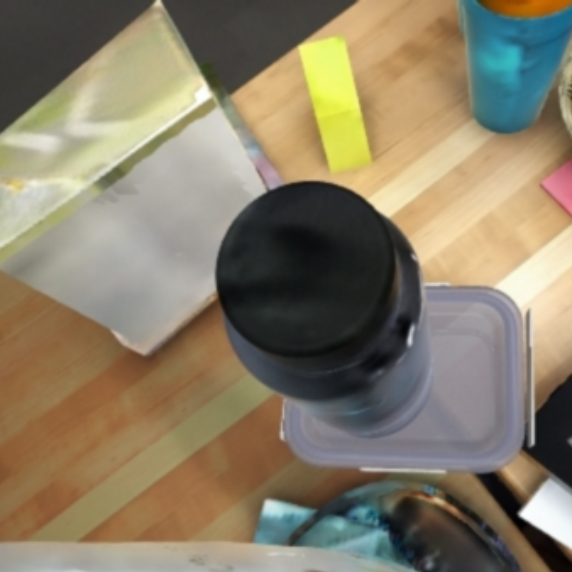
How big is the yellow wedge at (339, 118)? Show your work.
Physical size ~ 10.6 cm
Edges: (320, 40), (352, 167)
Size in pixels = sqrt((352 - 320)**2 + (167 - 40)**2) = 131 px
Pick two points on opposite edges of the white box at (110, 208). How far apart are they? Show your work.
Physical size ~ 14.8 cm
Edges: (24, 282), (224, 113)
Size in pixels = sqrt((224 - 24)**2 + (282 - 113)**2) = 262 px
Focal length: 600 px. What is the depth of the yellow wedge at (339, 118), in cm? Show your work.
Distance = focal length * physical size / size in pixels = 600 * 10.6 / 131 = 48.5 cm
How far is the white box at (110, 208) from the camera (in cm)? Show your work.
Distance = focal length * physical size / size in pixels = 600 * 14.8 / 262 = 33.9 cm
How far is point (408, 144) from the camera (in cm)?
53.6
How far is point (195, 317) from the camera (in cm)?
50.8
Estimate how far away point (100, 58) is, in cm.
33.3
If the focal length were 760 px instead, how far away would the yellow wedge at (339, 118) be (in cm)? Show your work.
Distance = focal length * physical size / size in pixels = 760 * 10.6 / 131 = 61.5 cm
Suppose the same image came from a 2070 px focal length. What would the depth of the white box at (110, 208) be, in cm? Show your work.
Distance = focal length * physical size / size in pixels = 2070 * 14.8 / 262 = 116.9 cm
